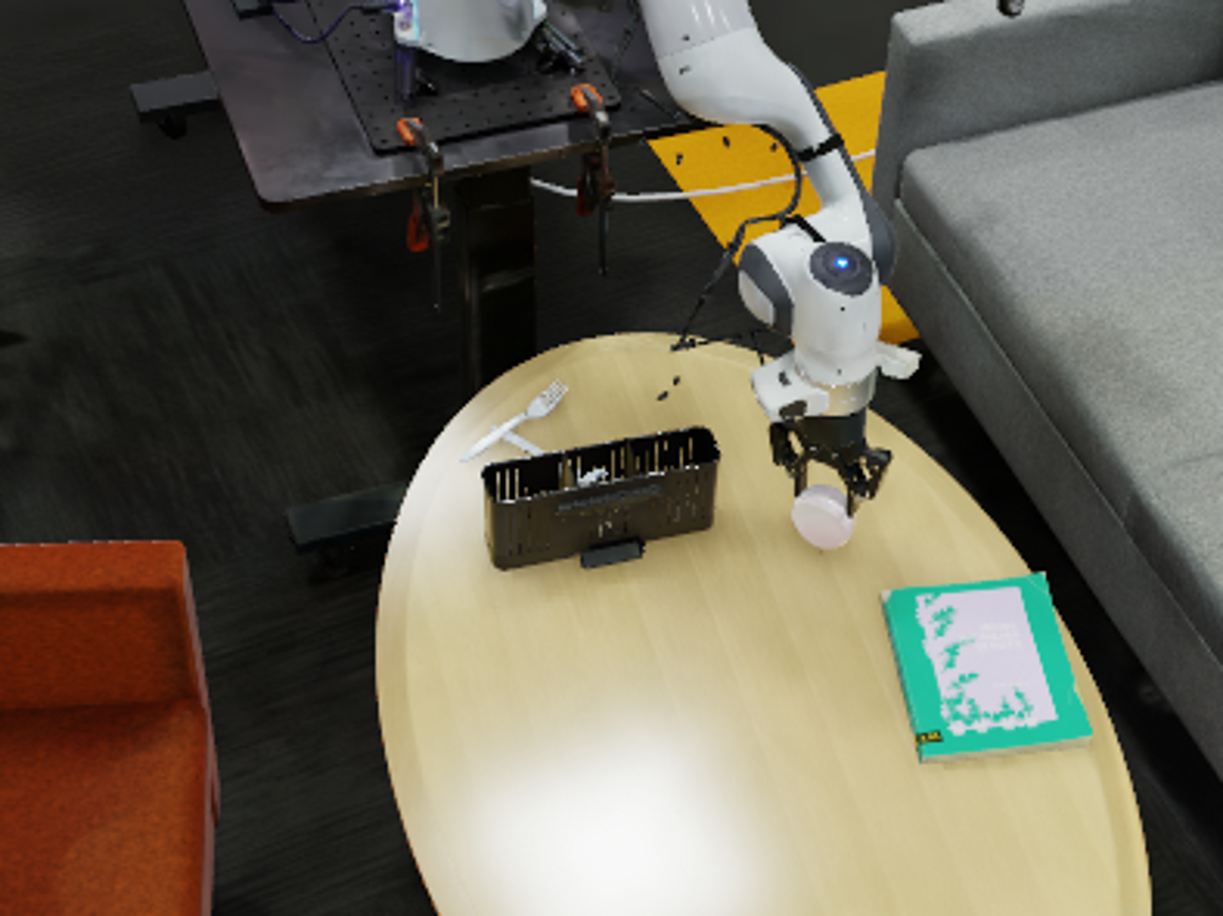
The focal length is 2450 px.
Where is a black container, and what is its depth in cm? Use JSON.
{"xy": [572, 510], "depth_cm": 267.8}
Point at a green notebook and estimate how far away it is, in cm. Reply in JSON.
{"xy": [997, 684], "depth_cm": 267.7}
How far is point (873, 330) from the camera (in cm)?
254.2
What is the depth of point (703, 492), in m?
2.749
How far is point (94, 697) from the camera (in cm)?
265.9
